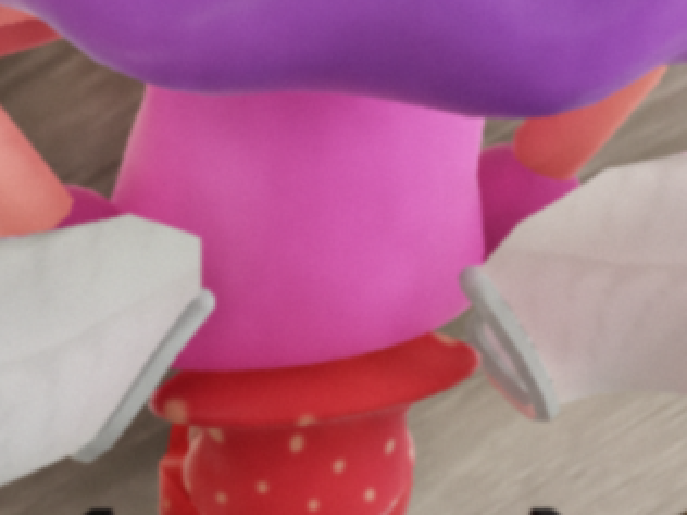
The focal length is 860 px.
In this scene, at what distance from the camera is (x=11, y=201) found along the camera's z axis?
76mm

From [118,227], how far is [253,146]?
0.01 metres

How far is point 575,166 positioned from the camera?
0.09 m

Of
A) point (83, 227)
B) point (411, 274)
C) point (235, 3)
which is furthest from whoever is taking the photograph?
point (411, 274)

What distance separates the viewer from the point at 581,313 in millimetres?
88

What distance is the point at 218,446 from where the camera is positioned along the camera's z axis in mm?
102

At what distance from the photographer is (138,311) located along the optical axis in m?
0.07

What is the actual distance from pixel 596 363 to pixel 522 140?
0.03 m

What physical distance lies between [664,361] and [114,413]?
0.06 meters

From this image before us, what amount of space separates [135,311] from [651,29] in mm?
47

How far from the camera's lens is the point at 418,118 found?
2.88 inches

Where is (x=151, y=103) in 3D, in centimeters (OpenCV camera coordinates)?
(-1.7, -1.4, 7.7)

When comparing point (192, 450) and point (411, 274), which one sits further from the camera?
point (192, 450)

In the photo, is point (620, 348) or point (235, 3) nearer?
point (235, 3)

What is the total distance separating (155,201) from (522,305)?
0.124ft

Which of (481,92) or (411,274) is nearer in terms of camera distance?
(481,92)

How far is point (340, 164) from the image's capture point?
73 mm

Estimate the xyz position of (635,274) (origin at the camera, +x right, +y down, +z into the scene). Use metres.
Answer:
(0.028, 0.002, 0.083)

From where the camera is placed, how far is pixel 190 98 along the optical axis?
2.83 inches

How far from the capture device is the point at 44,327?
2.55 inches

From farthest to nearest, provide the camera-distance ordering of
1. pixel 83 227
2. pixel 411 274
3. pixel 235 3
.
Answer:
pixel 411 274
pixel 83 227
pixel 235 3

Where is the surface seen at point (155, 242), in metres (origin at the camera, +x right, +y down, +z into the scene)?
(-0.014, -0.001, 0.065)

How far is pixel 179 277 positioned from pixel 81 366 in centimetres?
1.1
